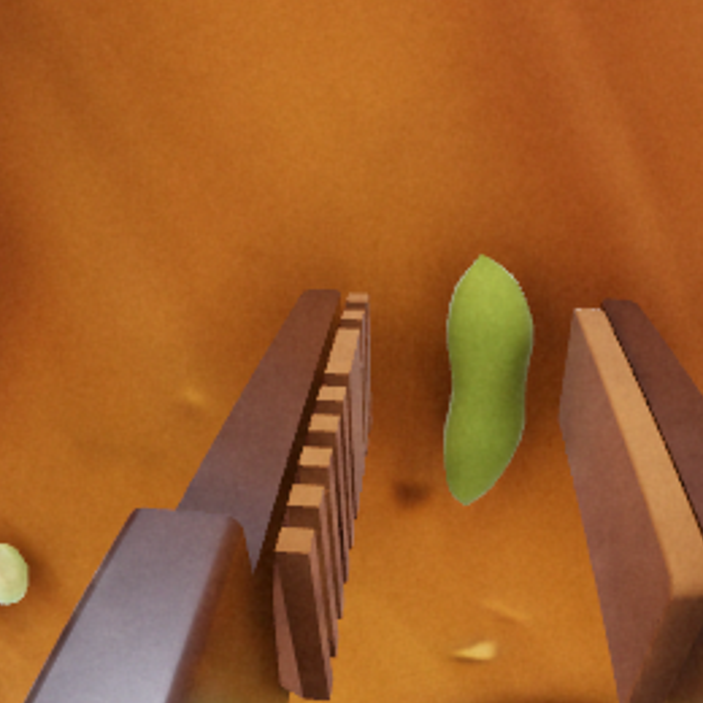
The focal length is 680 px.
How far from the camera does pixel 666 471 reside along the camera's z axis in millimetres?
43

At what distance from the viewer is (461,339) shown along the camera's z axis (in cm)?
6.9

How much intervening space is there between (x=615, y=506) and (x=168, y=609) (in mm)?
35

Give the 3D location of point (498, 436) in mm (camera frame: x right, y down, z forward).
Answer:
(17, 10, 75)

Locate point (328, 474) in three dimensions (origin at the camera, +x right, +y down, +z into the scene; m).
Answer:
(-0.002, 0.008, 0.044)

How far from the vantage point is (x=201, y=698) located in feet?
0.087

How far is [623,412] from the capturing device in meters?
0.050

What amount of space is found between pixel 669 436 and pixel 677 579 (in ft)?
0.047

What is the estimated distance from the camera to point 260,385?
0.178ft

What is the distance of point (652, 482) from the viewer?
42mm

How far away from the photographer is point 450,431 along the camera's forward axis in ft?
0.248

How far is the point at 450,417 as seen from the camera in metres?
0.076

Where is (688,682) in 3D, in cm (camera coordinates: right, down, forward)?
(2.1, 2.1, 3.6)

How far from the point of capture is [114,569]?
0.031 m

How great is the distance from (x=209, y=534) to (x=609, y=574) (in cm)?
3.2

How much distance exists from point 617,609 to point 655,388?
0.019 m
